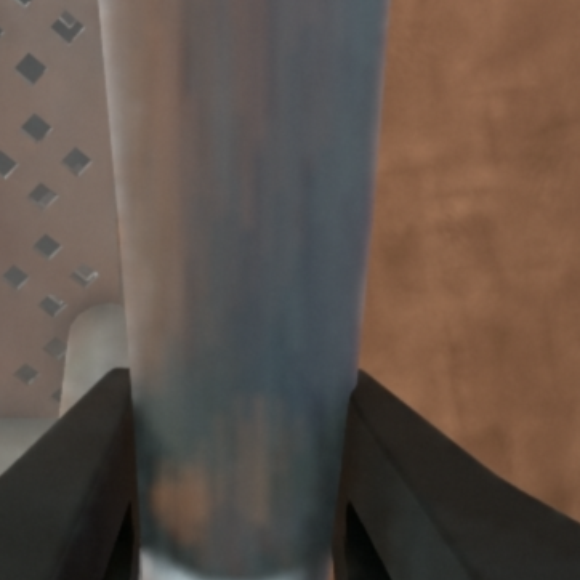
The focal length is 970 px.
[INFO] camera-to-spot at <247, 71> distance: 6.7 cm
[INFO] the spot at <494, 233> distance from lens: 122.3 cm
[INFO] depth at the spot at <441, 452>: 7.6 cm
